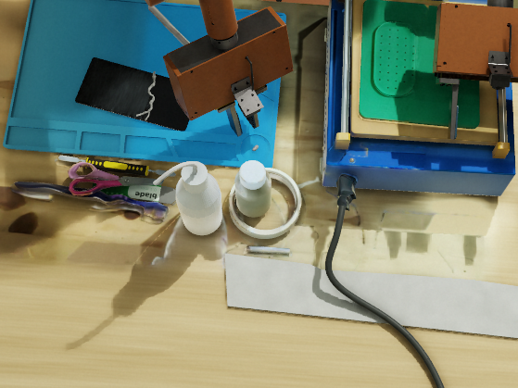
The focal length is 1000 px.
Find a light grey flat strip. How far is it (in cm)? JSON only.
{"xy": [399, 300], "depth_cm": 138.7}
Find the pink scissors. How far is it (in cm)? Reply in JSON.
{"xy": [96, 174], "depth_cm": 140.0}
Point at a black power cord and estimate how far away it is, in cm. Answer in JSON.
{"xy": [400, 327], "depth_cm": 136.5}
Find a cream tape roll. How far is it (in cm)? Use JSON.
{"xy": [290, 182], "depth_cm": 141.9}
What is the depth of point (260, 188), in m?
1.339
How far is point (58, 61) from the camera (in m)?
1.474
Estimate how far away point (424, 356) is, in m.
1.354
